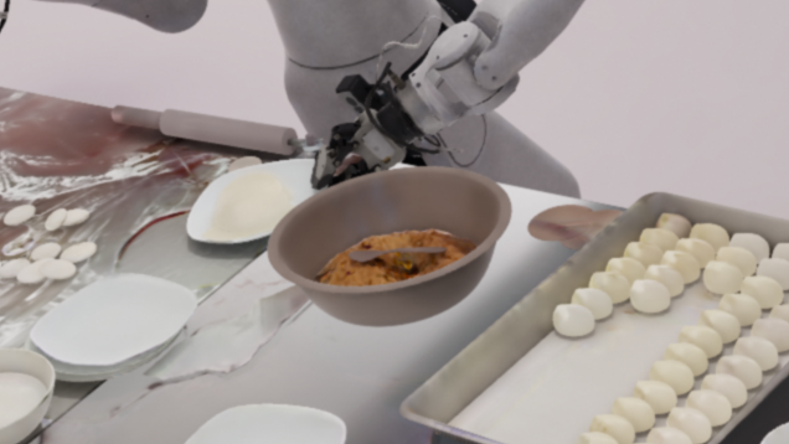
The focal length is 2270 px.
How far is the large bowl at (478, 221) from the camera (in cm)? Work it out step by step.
Physical size ≈ 27.2 cm
Edge pixels: (281, 275), (511, 218)
Size in the image = sqrt((511 - 281)^2 + (275 - 218)^2) = 237 px
Depth = focal length * physical size / size in the image = 2270 * 27.2 / 237 = 260.5 cm
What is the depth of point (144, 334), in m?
2.69
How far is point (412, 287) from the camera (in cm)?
255.5
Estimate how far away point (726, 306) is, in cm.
248.2
